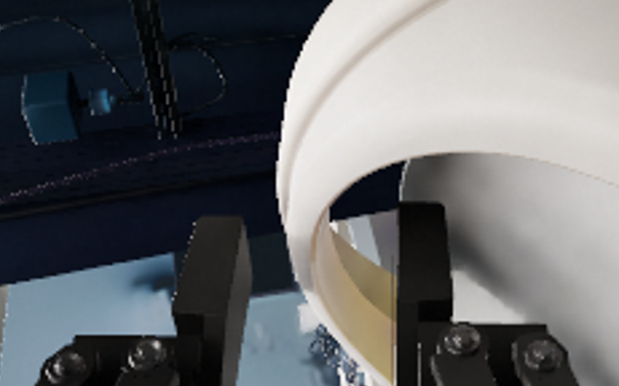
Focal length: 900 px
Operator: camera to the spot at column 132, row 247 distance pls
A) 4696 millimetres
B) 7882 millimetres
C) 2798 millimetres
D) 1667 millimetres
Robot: D) 1667 millimetres
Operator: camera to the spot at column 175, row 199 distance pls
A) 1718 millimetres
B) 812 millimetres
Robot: A) 1718 millimetres
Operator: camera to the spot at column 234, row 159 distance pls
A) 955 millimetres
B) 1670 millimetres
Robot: B) 1670 millimetres
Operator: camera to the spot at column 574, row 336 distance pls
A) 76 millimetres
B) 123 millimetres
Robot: B) 123 millimetres
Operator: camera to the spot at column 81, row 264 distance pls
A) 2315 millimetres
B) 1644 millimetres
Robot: B) 1644 millimetres
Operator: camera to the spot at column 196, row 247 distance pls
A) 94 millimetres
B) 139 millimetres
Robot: B) 139 millimetres
